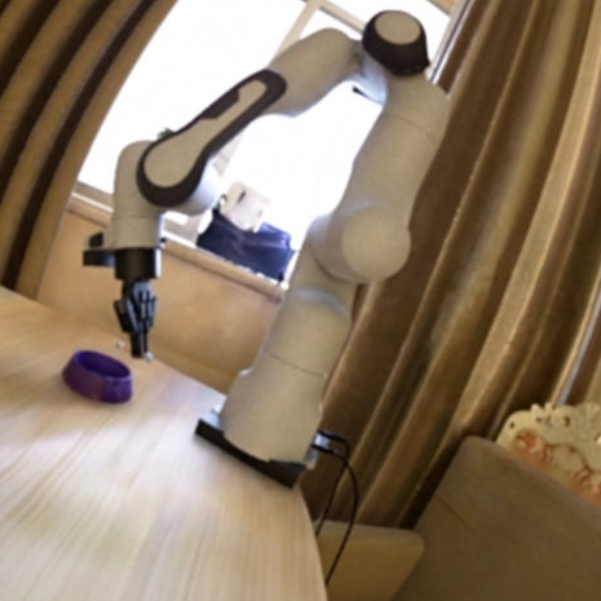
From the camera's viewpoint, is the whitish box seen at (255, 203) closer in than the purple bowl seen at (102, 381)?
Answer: no
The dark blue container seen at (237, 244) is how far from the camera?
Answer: It's roughly 1029mm from the lens.
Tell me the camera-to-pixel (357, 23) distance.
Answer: Depth: 1349mm.
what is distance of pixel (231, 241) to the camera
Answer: Depth: 1024mm.
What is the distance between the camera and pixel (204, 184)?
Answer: I'd estimate 547mm.
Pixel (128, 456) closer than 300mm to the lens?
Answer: no
